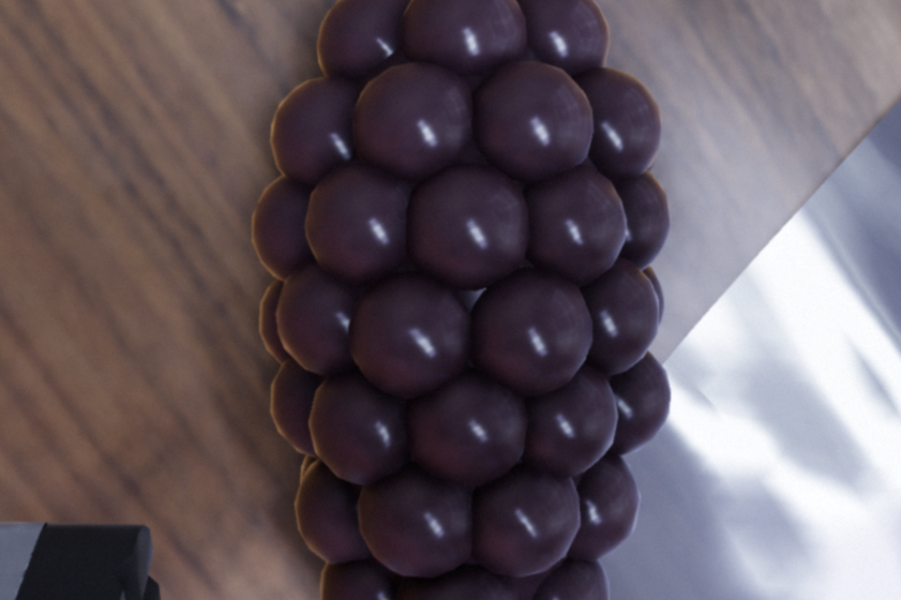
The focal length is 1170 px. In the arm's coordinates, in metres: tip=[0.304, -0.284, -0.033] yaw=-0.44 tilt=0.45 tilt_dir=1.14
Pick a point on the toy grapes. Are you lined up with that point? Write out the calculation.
Toy grapes: pixel (492, 300)
Spot straight below the gripper: (509, 469)
Gap right in the image ≈ -0.003 m
Gap up in the image ≈ 0.023 m
Image right, in the arm's axes = (cos(yaw), sin(yaw)) = (cos(-0.44), sin(-0.44)) = (0.905, -0.426)
Image up, in the arm's axes = (-sin(yaw), cos(yaw)) = (0.426, 0.905)
Move = gap right * image right + gap up * image up = -0.003 * (0.905, -0.426) + 0.023 * (0.426, 0.905) = (0.007, 0.022) m
Target = tip + move = (0.304, -0.284) + (0.007, 0.022) = (0.311, -0.262) m
Distance to move = sqrt(0.007^2 + 0.022^2) = 0.023 m
Lined up (within 0.02 m)? 0.023 >= 0.02, so no
